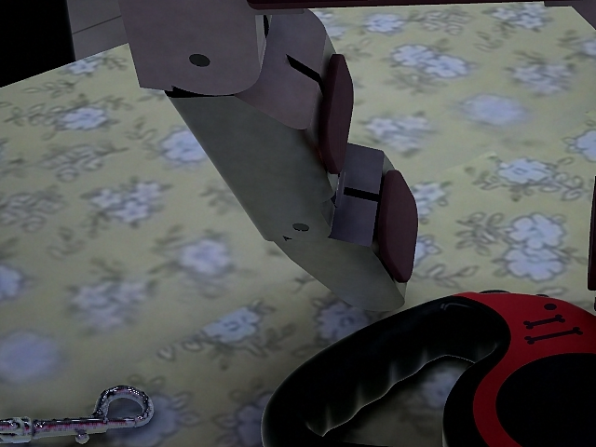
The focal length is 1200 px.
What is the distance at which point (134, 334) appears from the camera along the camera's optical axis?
1.320 ft

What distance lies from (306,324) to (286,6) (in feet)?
0.581

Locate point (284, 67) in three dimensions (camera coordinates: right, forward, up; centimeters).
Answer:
(-0.3, 29.8, 3.9)

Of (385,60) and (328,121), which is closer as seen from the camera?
(328,121)

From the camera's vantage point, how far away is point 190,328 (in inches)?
15.91

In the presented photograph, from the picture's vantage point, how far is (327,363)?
1.159 feet

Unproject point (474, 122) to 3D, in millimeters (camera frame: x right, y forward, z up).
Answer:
(74, 505, 43)

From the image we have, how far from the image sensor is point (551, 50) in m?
0.553

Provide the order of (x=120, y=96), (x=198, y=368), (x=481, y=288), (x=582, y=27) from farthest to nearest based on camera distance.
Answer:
1. (x=582, y=27)
2. (x=120, y=96)
3. (x=481, y=288)
4. (x=198, y=368)

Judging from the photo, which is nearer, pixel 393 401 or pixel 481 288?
pixel 393 401

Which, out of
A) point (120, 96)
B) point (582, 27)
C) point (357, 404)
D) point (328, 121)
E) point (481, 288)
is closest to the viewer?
point (328, 121)

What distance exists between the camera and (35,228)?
452 mm

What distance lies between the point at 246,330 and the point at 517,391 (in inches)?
4.22

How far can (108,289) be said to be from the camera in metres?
0.422

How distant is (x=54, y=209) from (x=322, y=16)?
7.48 inches

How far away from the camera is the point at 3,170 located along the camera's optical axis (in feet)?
1.589

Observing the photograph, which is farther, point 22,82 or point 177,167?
point 22,82

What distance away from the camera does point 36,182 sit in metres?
0.477

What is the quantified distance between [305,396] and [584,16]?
0.493 ft

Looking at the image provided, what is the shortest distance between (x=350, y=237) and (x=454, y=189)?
0.127 metres

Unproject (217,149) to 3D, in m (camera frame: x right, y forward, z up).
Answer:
(-0.021, 0.309, 0.019)

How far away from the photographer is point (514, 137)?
0.494m

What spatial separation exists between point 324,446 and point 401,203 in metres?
0.084
